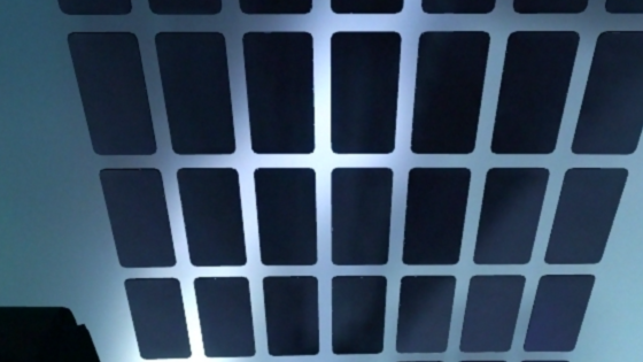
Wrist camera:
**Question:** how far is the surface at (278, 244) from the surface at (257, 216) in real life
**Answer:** 0.2 inches.

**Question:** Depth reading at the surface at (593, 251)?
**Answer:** 4.6 inches.

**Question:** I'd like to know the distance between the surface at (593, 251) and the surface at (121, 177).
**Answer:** 2.7 inches.

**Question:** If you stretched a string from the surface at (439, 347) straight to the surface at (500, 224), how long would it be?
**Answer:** 1.1 inches.

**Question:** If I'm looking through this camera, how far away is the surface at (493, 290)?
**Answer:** 4.8 inches.

